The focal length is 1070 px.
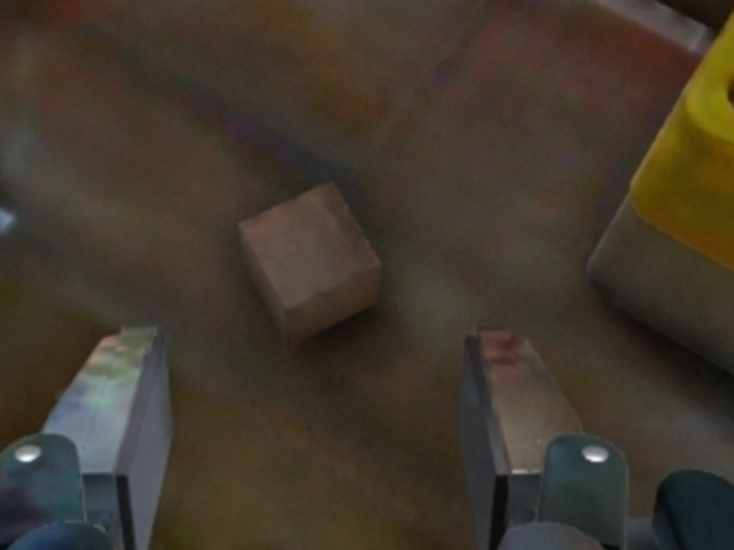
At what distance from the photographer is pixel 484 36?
0.237 m

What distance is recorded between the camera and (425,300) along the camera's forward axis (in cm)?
21.3

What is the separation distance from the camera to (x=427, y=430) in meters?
0.203

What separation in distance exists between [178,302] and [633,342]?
0.294 feet

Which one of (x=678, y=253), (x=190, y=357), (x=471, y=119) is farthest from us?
(x=471, y=119)

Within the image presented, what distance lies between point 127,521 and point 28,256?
9.7cm

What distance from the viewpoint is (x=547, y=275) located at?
216 mm

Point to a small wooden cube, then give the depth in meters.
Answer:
(319, 232), 0.196 meters

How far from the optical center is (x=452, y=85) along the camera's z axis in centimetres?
23.2

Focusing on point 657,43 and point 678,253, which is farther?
point 657,43

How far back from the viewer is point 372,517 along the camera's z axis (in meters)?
0.196

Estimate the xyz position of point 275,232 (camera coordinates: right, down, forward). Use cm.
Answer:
(-1.7, -0.8, 19.6)

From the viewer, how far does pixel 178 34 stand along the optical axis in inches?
9.25

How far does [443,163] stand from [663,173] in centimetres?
6.6

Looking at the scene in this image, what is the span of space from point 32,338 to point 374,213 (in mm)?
72

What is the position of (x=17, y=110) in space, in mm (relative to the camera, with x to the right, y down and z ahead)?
(-74, -35, 226)

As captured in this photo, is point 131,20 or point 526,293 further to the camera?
point 131,20

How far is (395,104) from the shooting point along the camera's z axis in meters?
0.230
